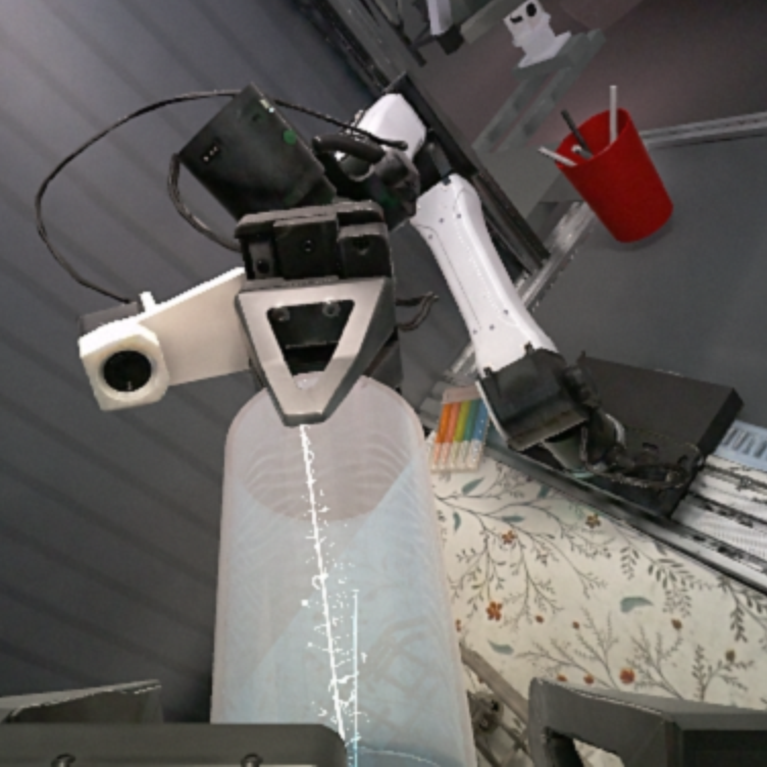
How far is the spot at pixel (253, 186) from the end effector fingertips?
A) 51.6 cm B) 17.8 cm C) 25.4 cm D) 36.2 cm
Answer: C
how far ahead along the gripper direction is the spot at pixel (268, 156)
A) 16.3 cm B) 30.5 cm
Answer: A
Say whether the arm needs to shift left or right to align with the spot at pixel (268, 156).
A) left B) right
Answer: A
